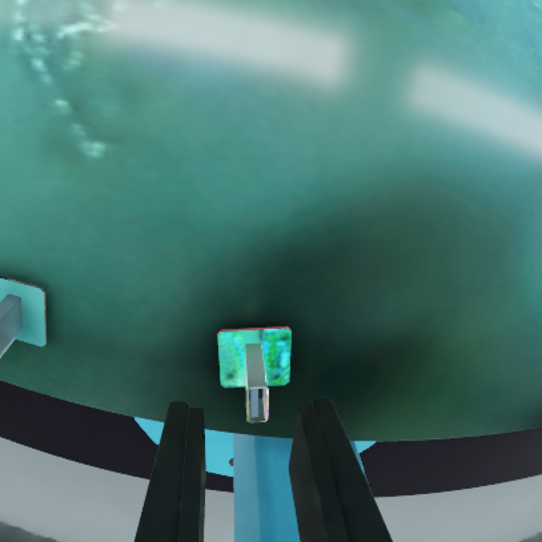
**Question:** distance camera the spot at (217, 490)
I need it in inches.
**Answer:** I'd say 49.9 inches.

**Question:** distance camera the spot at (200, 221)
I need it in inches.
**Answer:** I'd say 4.3 inches.

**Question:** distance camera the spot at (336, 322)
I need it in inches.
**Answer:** I'd say 5.0 inches.

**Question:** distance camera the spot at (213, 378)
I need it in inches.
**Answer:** I'd say 5.2 inches.

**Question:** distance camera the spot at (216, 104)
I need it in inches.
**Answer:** I'd say 3.8 inches.

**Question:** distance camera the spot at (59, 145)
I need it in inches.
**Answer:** I'd say 3.8 inches.

